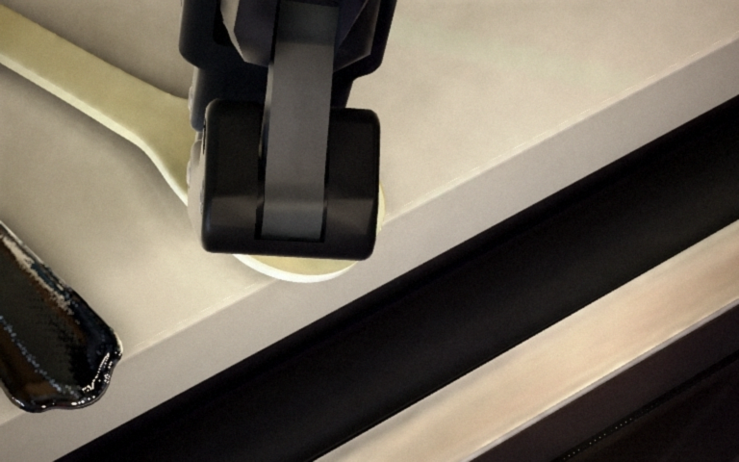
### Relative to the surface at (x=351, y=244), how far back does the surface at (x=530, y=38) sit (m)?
~0.146 meters

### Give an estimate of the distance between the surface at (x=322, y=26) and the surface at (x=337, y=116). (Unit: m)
~0.016 meters

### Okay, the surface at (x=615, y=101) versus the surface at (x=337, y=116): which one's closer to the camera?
the surface at (x=337, y=116)

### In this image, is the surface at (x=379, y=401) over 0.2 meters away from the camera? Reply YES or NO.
YES

